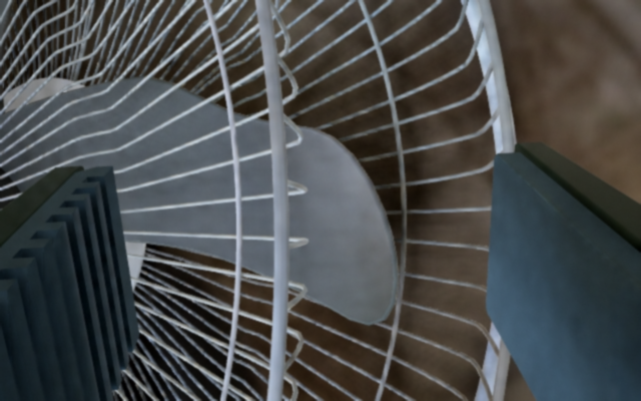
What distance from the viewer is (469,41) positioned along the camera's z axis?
8.06 inches

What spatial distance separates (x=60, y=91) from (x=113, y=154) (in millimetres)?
28

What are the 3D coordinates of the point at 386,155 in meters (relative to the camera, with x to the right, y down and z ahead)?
(0.021, -0.014, 0.204)

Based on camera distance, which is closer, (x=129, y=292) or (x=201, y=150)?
(x=129, y=292)

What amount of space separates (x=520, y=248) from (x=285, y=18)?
7.17 inches

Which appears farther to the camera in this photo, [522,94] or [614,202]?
[522,94]

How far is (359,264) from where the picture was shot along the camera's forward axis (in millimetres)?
175

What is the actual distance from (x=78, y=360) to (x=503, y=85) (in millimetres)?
109

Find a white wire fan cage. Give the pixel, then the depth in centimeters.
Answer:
[280, 307], 9.7 centimeters

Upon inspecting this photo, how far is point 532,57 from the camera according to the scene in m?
0.196

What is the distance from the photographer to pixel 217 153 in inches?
7.63

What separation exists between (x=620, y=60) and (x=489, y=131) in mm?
41

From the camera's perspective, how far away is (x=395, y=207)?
0.707 ft

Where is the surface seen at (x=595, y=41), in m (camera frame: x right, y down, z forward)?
(0.079, -0.046, 0.187)

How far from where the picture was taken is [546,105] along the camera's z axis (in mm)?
193

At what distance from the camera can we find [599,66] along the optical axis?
0.187 m

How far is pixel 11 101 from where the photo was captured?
20.9cm

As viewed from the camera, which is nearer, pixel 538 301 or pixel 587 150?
pixel 538 301
